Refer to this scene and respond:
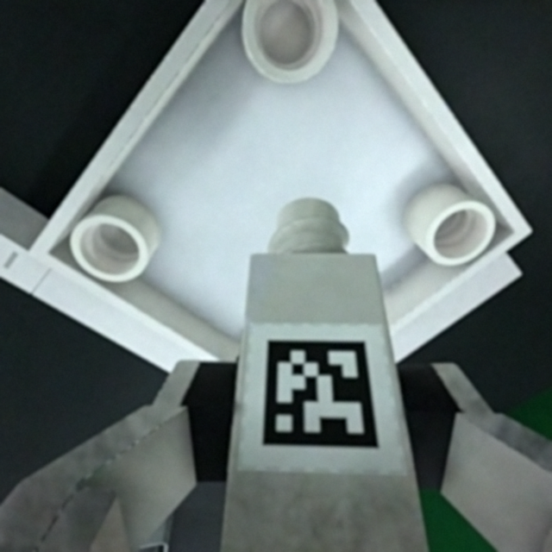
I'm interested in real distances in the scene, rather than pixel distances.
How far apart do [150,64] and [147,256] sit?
8.1 centimetres

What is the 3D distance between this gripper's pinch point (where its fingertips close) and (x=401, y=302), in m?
0.128

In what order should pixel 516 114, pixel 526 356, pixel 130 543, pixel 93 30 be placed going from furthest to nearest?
pixel 526 356 → pixel 516 114 → pixel 93 30 → pixel 130 543

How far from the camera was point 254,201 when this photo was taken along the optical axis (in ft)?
0.570

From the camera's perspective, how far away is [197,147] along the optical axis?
0.523 feet

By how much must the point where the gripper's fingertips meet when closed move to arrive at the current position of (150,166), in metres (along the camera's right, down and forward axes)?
(-0.066, -0.076, 0.082)

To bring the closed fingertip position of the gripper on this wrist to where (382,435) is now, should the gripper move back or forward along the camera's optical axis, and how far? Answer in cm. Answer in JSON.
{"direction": "back", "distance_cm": 2.1}

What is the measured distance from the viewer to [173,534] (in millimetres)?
340

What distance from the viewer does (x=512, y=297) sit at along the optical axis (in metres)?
0.225

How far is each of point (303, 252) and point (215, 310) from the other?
126 millimetres

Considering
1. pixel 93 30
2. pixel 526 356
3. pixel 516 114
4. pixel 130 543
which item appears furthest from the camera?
pixel 526 356

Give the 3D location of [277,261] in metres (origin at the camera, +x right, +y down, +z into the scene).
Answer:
(0.000, -0.003, 0.082)

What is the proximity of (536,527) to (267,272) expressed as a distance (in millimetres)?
61

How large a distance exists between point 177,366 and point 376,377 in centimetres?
4.0

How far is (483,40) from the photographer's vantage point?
0.153 meters

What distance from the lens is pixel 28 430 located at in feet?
0.832

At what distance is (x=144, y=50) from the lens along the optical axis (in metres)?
0.146

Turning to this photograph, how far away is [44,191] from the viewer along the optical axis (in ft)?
0.562

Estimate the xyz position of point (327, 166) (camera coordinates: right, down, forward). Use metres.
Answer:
(0.025, -0.052, 0.168)

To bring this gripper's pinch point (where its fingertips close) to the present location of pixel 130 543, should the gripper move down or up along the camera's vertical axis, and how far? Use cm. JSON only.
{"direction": "down", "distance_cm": 1.7}

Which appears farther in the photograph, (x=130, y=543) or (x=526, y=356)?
(x=526, y=356)

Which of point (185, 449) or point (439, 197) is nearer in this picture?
point (185, 449)

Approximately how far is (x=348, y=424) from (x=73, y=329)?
8.01 inches

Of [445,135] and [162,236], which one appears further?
[162,236]

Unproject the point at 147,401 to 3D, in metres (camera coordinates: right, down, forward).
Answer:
(-0.091, 0.088, 0.248)

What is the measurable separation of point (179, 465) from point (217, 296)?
14.0cm

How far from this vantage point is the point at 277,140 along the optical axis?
0.526 feet
